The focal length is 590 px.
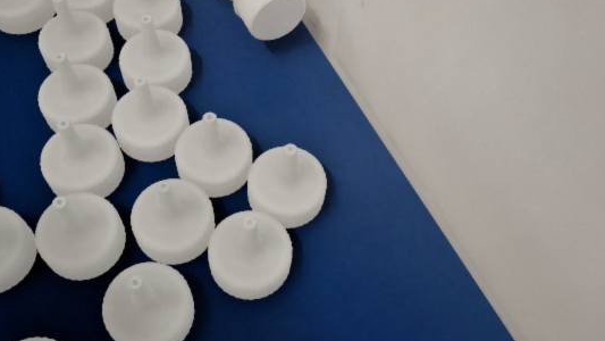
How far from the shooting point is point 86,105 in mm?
255

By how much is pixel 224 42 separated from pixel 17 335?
0.163 metres

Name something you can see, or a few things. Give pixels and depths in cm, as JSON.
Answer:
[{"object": "bare cap", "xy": [248, 249], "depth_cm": 22.1}, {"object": "white spout cap", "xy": [74, 250], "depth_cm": 22.3}]

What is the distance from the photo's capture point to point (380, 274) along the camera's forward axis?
0.244 meters

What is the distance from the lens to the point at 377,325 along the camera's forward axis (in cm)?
23.4

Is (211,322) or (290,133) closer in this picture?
(211,322)

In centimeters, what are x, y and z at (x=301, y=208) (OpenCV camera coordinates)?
(-0.1, 1.5, 24.0)

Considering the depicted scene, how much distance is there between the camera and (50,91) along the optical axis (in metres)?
0.257

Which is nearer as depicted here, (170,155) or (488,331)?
(488,331)

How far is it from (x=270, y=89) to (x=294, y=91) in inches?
0.45

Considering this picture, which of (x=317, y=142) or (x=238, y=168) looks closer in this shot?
(x=238, y=168)

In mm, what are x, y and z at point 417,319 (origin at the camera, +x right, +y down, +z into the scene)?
(45, 58, 236)

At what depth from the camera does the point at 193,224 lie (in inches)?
9.14

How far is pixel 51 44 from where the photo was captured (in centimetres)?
27.0

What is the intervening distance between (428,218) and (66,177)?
0.152m

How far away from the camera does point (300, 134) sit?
0.273 meters

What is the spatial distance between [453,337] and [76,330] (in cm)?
14.4

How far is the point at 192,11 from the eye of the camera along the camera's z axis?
30.4 centimetres
